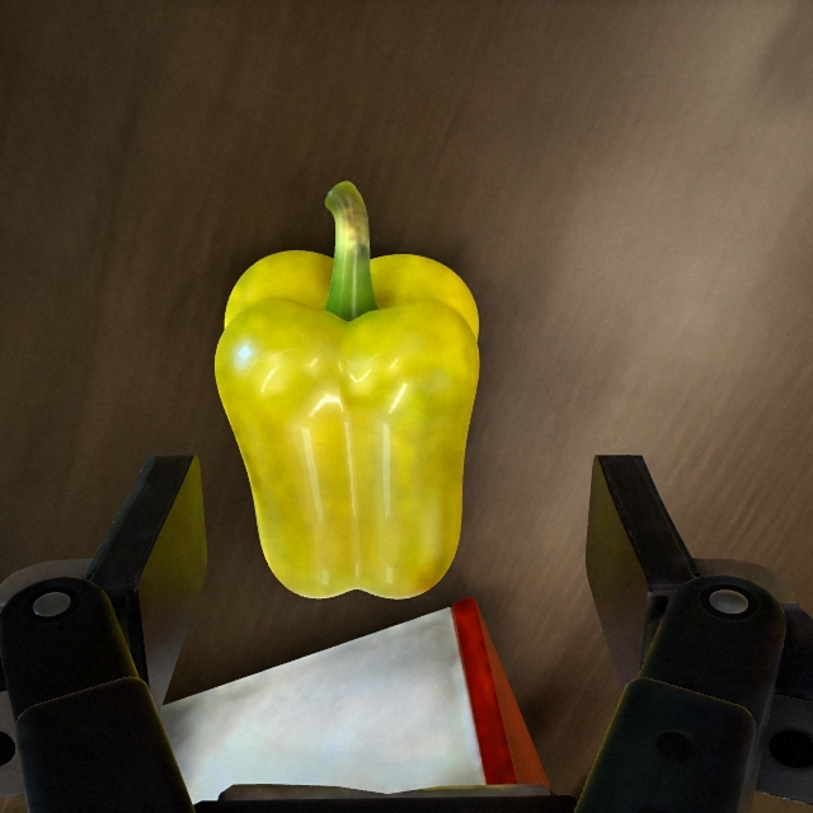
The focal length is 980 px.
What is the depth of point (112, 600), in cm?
11.8
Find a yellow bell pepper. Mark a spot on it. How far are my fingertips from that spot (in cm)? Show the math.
Where the fingertips would meet: pixel (395, 492), depth ≈ 16.0 cm
Yellow bell pepper: pixel (348, 403), depth ≈ 15.0 cm
Ahead = object depth − fingertip depth = 15.0 − 16.0 = -1.0 cm
Right of the fingertips ≈ -0.7 cm
Down from the fingertips ≈ -1.5 cm
Straight-line distance = √(ahead² + right² + down²) = √((-1.0)² + (-0.7)² + (-1.5)²) = 1.9 cm
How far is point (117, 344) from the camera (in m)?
0.193
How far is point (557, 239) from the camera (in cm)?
18.5
